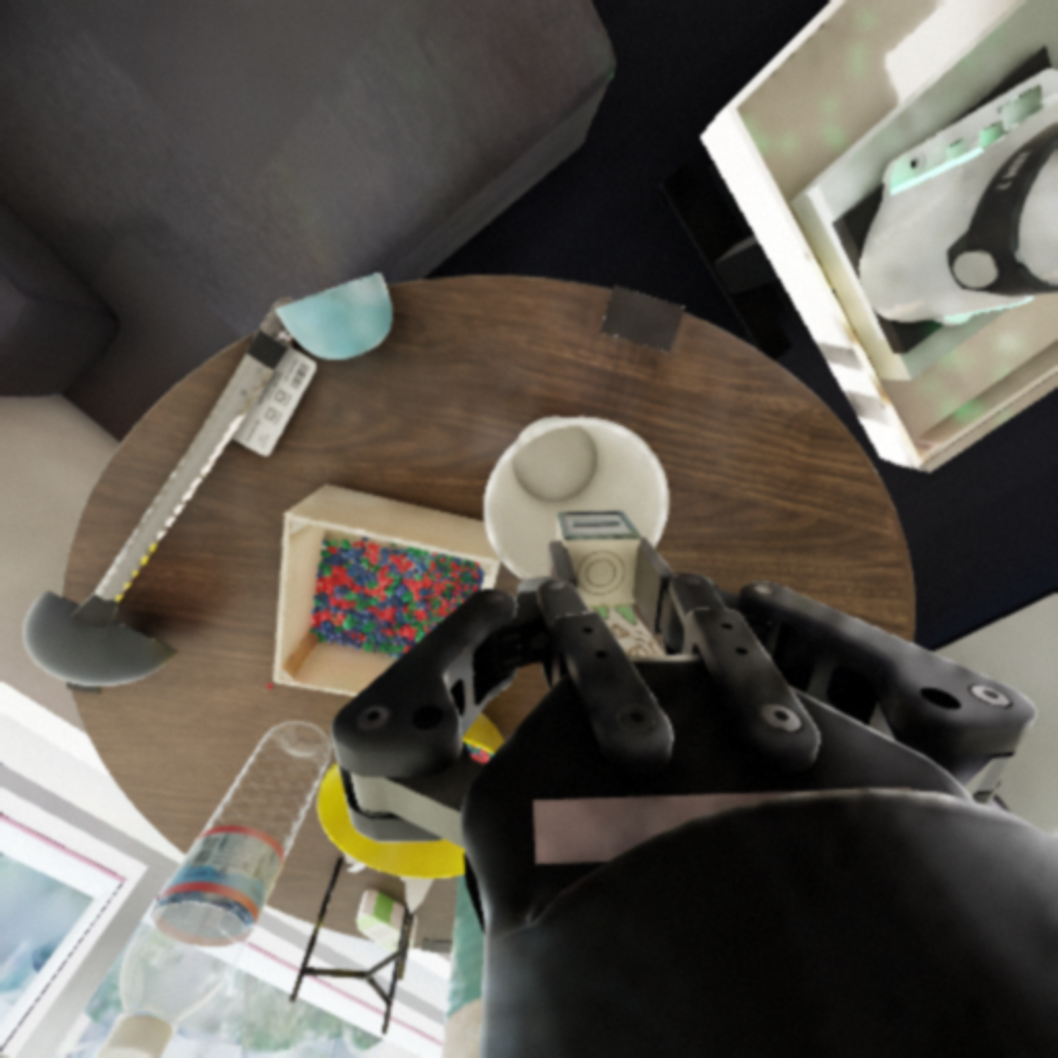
1. Estimate the water bottle at (x=168, y=951)'s real width, not how big it looks in the image. (Unit: m) Roughly is fine. Just the number.
0.06
2. How long is the teal scoop at (x=346, y=310)? (Unit: m) Roughly is fine. Just the number.
0.05
3. Okay, the teal scoop at (x=346, y=310) versus the wooden box at (x=315, y=672): which one's closer to the camera?
teal scoop
4. Next: the small beige cube at (x=596, y=534) or the water bottle at (x=168, y=951), which is closer to the camera?
small beige cube
5. what depth is the dark grey ladle at (x=263, y=370) at
(Unit: m) Roughly is fine. Just the number.
0.26
6. What is the Euclidean distance between the water bottle at (x=168, y=951) and the small beige cube at (x=596, y=534)? (Unit: m) Roughly is fine. Just the number.
0.34
7. What distance separates the gravel at (x=325, y=585) from the camera? (Unit: m) Roughly is fine. Just the number.
0.33
